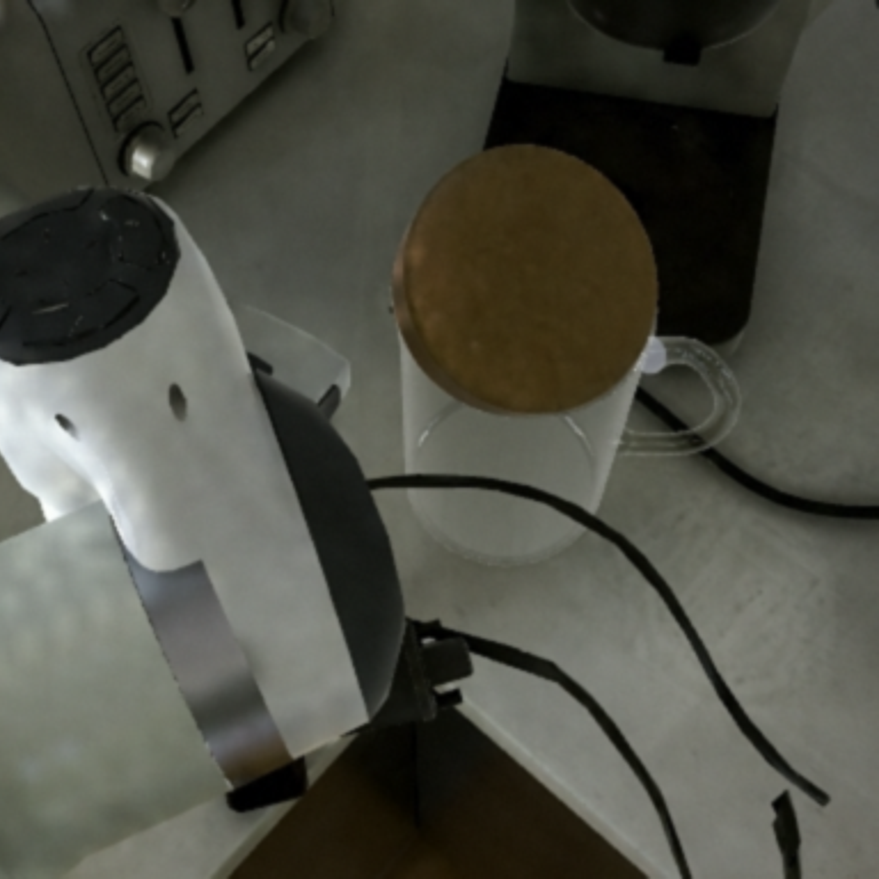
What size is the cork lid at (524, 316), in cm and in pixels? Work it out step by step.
Real size ~ 11.6 cm
Opposite edges: (524, 144), (524, 414)
Apparent size = 414 - 144 = 270 px
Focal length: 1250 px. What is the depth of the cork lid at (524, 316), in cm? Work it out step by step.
Depth = focal length * real size / apparent size = 1250 * 11.6 / 270 = 53.7 cm
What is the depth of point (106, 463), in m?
0.338
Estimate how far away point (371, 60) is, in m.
0.874
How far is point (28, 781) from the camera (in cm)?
32.8
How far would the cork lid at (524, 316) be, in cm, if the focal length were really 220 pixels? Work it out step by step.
Depth = focal length * real size / apparent size = 220 * 11.6 / 270 = 9.5 cm
